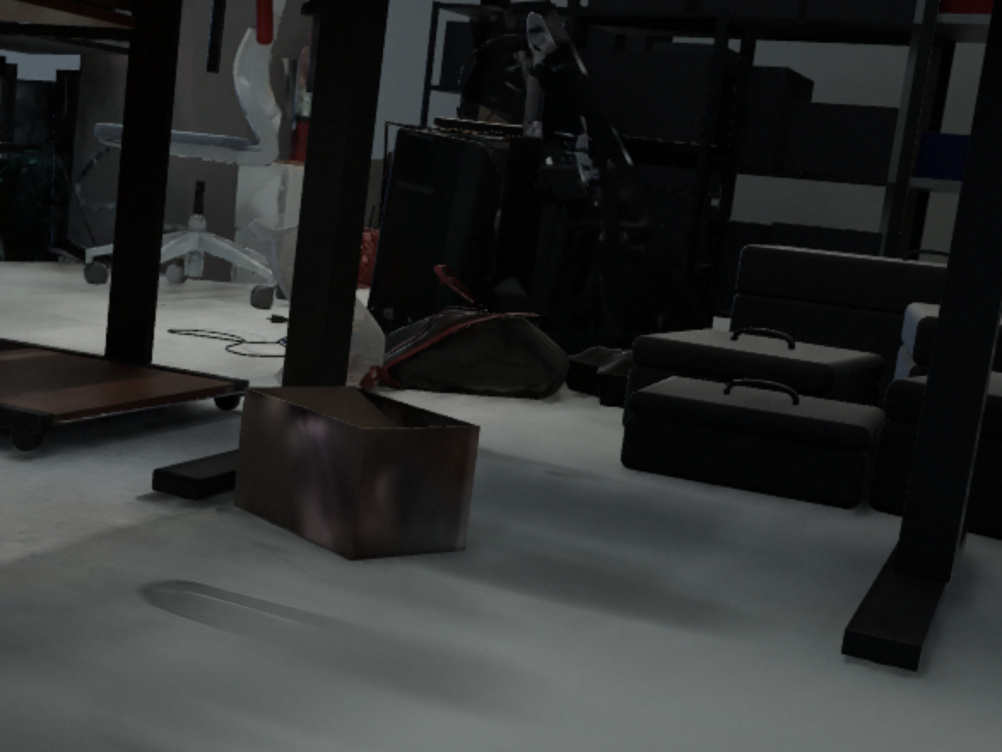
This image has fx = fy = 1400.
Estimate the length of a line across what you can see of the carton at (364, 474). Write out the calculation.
Real span ≈ 27.5 cm
Edge pixels: (237, 459), (471, 488)
Span in pixels = √((471 − 237)² + (488 − 459)²) = 236 px
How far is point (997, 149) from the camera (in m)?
1.420
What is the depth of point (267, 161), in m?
3.764
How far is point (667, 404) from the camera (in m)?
2.043
